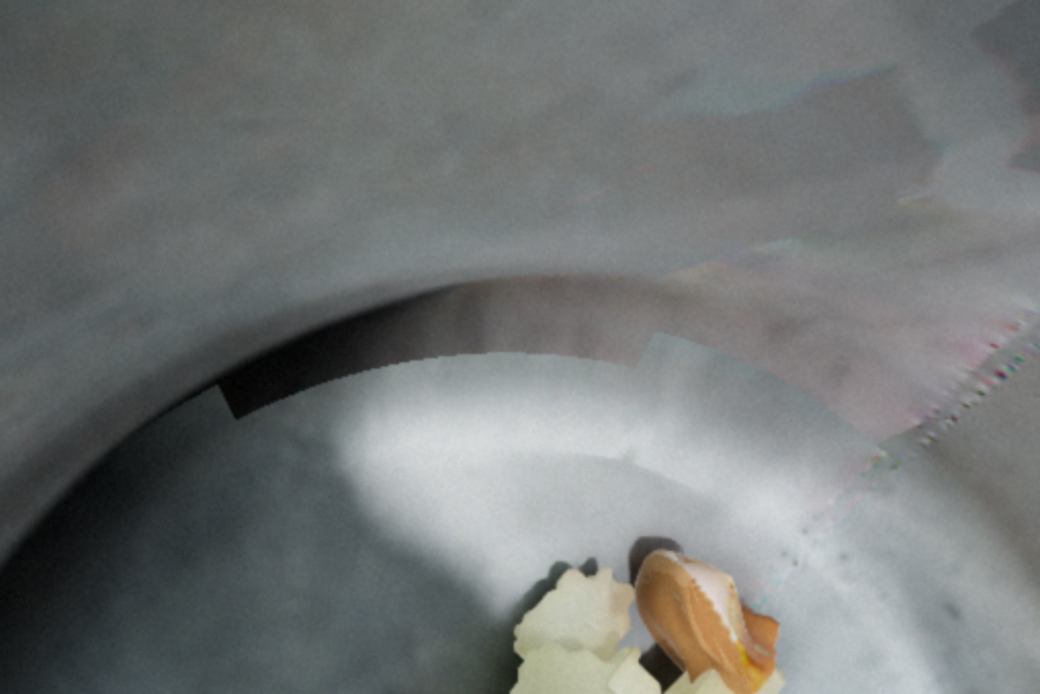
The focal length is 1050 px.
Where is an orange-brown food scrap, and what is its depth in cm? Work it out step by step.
Location: (676, 592)
Opposite edges: (643, 565), (765, 682)
Apparent size = sqrt((765 - 643)**2 + (682 - 565)**2) = 169 px
Physical size ~ 3.0 cm
Depth = focal length * physical size / apparent size = 1050 * 3.0 / 169 = 18.6 cm
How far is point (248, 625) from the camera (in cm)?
18.8
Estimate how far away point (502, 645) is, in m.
0.20
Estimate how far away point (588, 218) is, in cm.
12.9
